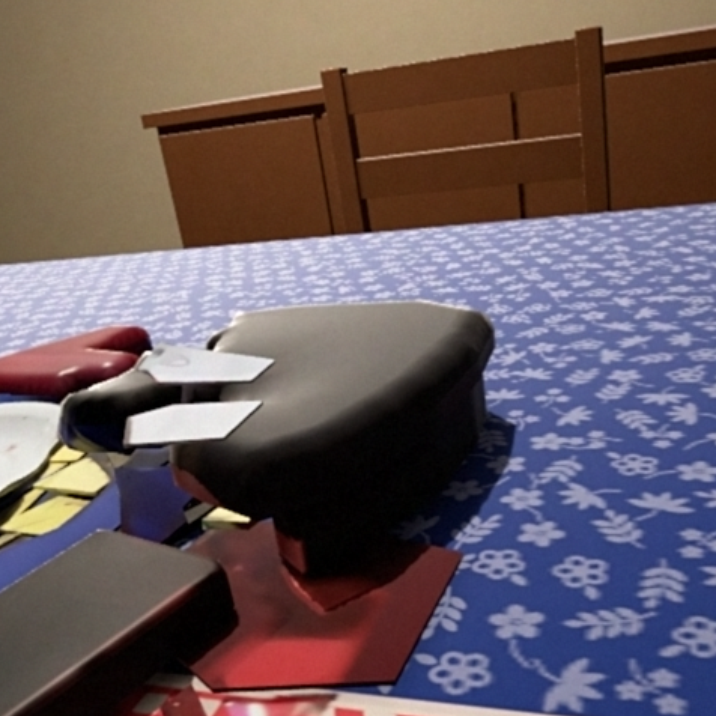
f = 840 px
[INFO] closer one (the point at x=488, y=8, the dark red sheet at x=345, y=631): The dark red sheet at x=345, y=631
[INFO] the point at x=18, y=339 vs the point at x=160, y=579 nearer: The point at x=160, y=579
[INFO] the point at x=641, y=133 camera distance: 145.1 cm
